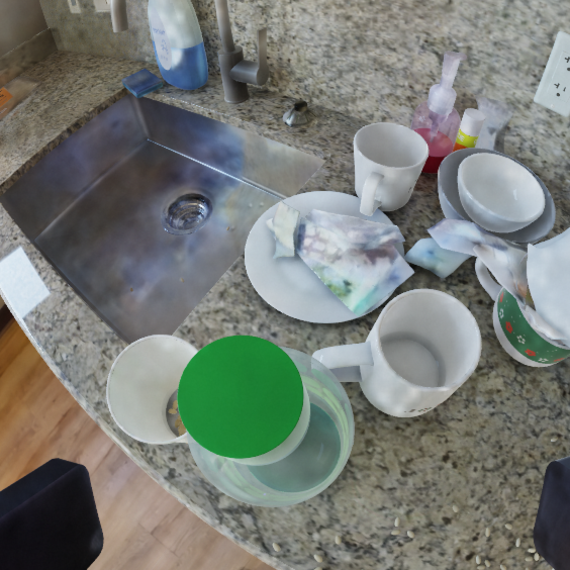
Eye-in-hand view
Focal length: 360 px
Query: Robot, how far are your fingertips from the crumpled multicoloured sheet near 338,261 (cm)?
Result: 35.0 cm.
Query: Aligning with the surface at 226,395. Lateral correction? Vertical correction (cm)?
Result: Left: 2.8 cm / up: 1.2 cm.
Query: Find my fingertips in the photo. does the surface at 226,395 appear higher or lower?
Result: Higher.
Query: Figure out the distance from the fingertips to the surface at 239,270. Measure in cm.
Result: 37.8 cm.
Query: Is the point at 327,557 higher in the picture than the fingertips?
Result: No.
